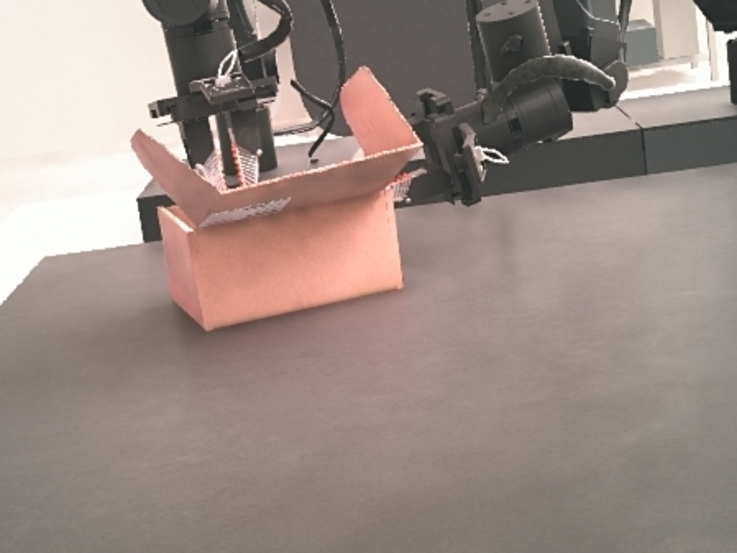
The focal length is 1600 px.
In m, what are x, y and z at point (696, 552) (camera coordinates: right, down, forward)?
(0.159, 0.133, 0.775)

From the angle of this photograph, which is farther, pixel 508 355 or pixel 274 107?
pixel 274 107

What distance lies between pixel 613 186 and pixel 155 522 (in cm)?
84.4

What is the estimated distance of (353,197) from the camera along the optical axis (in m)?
1.31

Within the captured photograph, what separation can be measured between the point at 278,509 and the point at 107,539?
0.10 meters

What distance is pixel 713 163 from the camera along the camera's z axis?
1.70 meters

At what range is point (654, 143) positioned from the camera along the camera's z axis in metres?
1.69

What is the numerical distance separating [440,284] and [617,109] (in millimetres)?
578

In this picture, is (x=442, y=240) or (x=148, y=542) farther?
(x=442, y=240)

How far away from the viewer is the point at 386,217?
1328mm

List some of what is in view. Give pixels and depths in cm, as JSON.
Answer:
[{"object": "open cardboard box", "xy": [330, 227], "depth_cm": 131.3}]

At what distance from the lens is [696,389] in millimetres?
1000

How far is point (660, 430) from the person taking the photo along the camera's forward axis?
940mm

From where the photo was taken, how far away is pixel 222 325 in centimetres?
129.9

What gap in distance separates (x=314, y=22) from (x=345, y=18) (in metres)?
0.07

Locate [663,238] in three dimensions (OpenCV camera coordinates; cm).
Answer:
(25.5, -3.3, 138.7)

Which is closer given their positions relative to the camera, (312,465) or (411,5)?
(312,465)

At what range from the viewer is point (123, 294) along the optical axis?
4.800 feet
